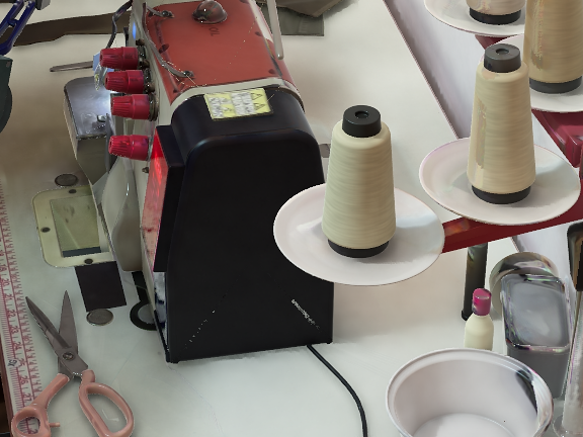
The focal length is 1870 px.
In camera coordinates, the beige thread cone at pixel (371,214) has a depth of 1.38m.
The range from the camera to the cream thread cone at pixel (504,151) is 1.44m.
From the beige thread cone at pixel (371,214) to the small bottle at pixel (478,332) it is 0.32m.
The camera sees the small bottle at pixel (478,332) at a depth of 1.66m.
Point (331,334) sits 1.77m from the camera.
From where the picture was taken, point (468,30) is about 1.63m away.
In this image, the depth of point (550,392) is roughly 1.62m.
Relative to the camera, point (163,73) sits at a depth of 1.72m.
